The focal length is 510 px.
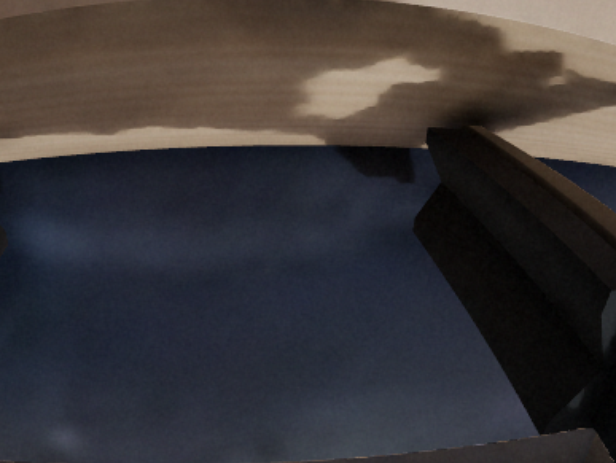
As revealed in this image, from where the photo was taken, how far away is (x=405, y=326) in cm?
11.5

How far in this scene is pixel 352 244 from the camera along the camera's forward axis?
11.4 centimetres

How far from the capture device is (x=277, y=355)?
0.11 m

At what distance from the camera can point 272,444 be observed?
0.356 feet

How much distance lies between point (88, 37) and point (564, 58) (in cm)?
5.6

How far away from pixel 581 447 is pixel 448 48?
46 millimetres

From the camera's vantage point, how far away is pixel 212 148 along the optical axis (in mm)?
109

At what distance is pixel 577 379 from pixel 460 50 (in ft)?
0.13

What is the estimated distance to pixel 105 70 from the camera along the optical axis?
59mm

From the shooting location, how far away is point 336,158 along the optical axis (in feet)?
0.38

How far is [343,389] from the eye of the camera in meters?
0.11

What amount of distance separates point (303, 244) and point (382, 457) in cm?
8.6

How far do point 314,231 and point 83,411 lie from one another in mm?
65

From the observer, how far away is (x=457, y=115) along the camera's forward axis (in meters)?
0.09

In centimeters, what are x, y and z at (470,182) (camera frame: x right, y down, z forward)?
(2.6, -0.8, 7.9)

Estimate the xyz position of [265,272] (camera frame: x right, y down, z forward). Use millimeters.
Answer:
(-9, 9, 110)

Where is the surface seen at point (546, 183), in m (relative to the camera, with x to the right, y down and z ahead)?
(0.035, -0.008, 0.071)

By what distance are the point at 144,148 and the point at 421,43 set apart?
0.223 feet
